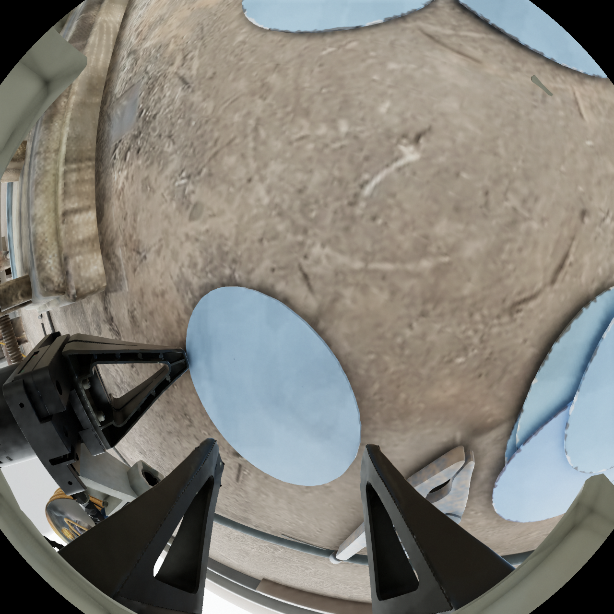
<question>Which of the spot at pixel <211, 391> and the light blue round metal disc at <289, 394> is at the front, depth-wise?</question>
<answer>the light blue round metal disc at <289, 394></answer>
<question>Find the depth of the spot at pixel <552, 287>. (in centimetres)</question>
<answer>7.2 centimetres</answer>
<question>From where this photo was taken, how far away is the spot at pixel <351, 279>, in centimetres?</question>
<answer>10.4 centimetres</answer>
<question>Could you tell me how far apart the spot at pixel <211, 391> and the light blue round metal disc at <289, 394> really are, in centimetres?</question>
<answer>6.5 centimetres</answer>
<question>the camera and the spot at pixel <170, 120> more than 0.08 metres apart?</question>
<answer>yes</answer>
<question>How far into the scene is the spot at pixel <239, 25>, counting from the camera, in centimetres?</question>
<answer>8.2 centimetres</answer>
